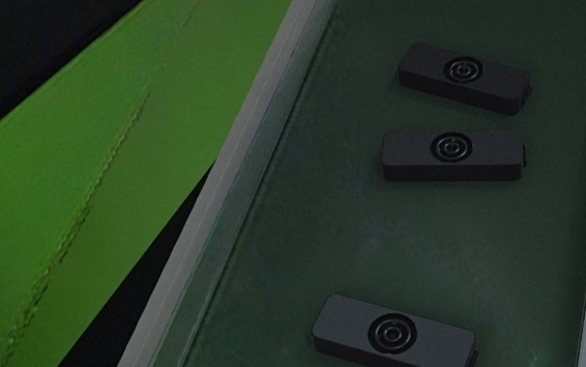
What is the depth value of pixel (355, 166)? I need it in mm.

~926 mm

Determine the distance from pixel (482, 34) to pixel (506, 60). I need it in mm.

~46 mm

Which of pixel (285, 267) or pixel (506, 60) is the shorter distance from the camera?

pixel (285, 267)

